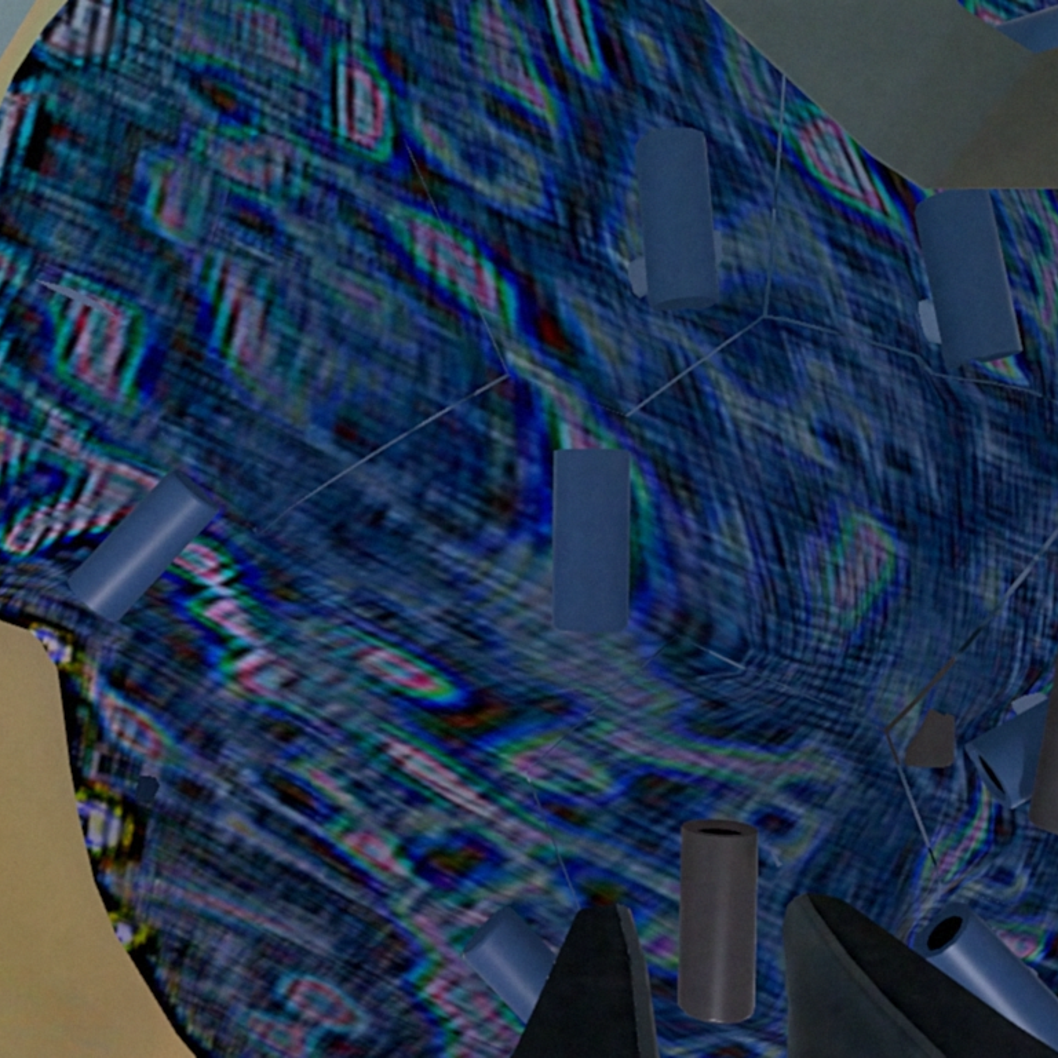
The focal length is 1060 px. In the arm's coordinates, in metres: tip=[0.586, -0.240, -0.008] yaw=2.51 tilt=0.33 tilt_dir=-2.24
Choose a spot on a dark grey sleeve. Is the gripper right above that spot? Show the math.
Dark grey sleeve: at (733, 893)
Where the gripper would land: (682, 897)
Gap right in the image ≈ 0.005 m
Gap up in the image ≈ 0.002 m
Image right, in the arm's axes = (cos(yaw), sin(yaw)) = (cos(2.51), sin(2.51)) = (-0.807, 0.590)
Image up, in the arm's axes = (-sin(yaw), cos(yaw)) = (-0.590, -0.807)
Move = gap right * image right + gap up * image up = 0.005 * (-0.807, 0.590) + 0.002 * (-0.590, -0.807) = (-0.005, 0.001) m
New position = tip + move = (0.586, -0.240) + (-0.005, 0.001) = (0.581, -0.239) m
Length of the move = sqrt((-0.005)^2 + 0.001^2) = 0.005 m
Lined up (within 0.02 m)? 0.005 < 0.02, so yes
